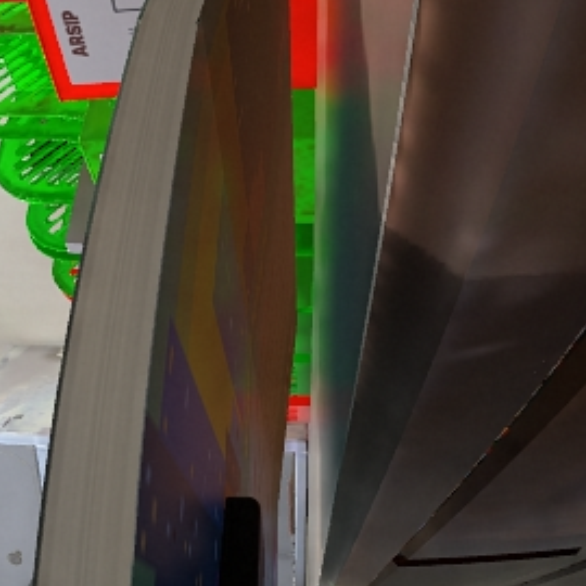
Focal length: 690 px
distance from the point at (x=450, y=467) to the green basket located at (x=20, y=135) = 18.7 inches
nearest to cam (the textbook located at (x=172, y=419)|the point at (x=450, y=467)) = the textbook located at (x=172, y=419)
true distance the textbook located at (x=172, y=419) to the point at (x=467, y=372) = 1.2 inches
straight-line distance the point at (x=517, y=435) to the point at (x=402, y=42) = 6.3 inches
camera depth of the green basket located at (x=20, y=135) = 19.2 inches
range to the point at (x=467, y=372) = 2.7 inches
lens-to-point at (x=402, y=42) distance = 1.6 inches
the point at (x=517, y=435) depth = 7.1 inches
